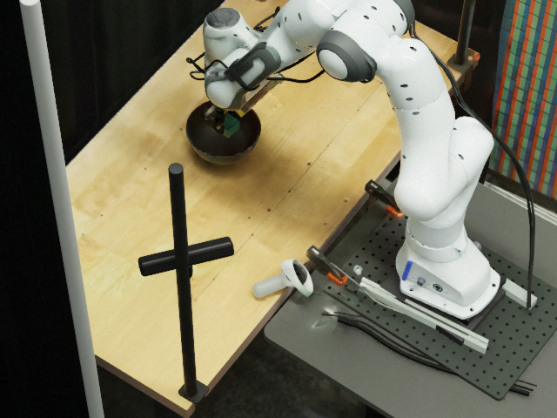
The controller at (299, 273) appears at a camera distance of 3.62m.
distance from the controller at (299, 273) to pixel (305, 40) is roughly 0.59m
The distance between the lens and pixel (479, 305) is 3.54m.
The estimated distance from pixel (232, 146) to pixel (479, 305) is 0.70m.
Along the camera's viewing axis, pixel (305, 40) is 3.26m out.
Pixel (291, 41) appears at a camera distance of 3.29m.
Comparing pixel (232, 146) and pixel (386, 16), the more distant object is pixel (232, 146).
